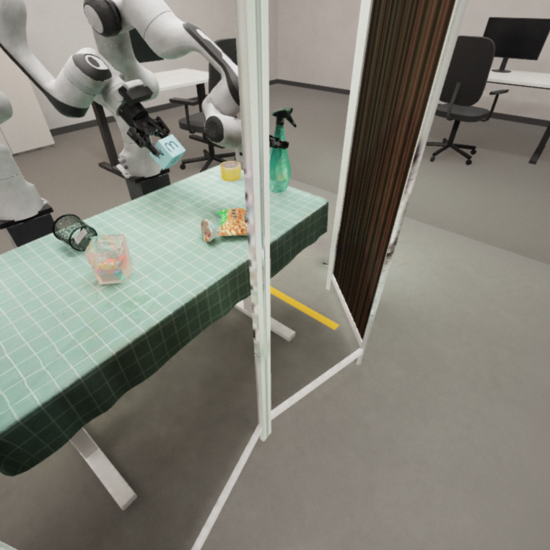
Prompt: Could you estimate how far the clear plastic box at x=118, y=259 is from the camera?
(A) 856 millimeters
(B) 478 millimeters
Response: A

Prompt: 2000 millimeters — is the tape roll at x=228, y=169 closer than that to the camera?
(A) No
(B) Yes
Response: B

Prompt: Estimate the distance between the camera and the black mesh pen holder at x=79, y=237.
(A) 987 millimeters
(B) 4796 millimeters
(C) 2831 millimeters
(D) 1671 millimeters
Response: A

